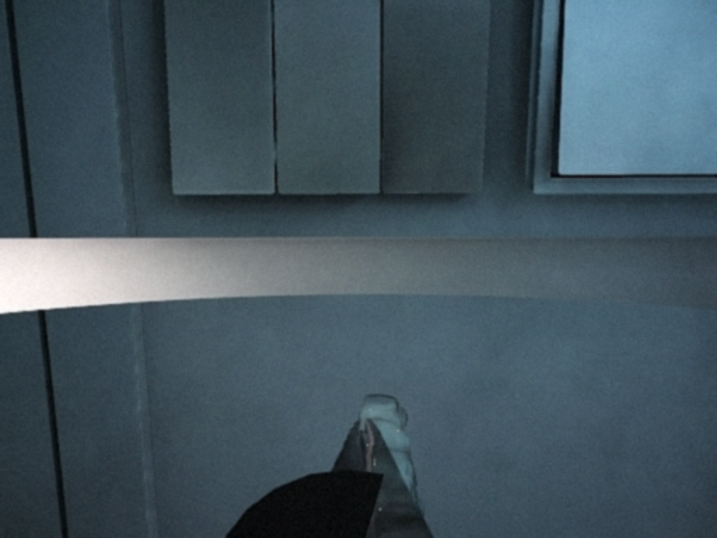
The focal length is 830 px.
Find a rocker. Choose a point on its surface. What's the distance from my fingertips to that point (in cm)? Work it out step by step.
Where the fingertips would meet: at (365, 448), depth: about 13.7 cm
Rocker: at (318, 52), depth: about 21.7 cm
Ahead = object depth - fingertip depth = 21.7 - 13.7 = 8.0 cm
Right of the fingertips: about -1.2 cm
Down from the fingertips: about -8.6 cm
Total distance = sqrt(ahead^2 + right^2 + down^2) = sqrt(8.0^2 + (-1.2)^2 + (-8.6)^2) = 11.8 cm
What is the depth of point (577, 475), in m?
0.26
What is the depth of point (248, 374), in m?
0.25
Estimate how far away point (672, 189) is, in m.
0.23
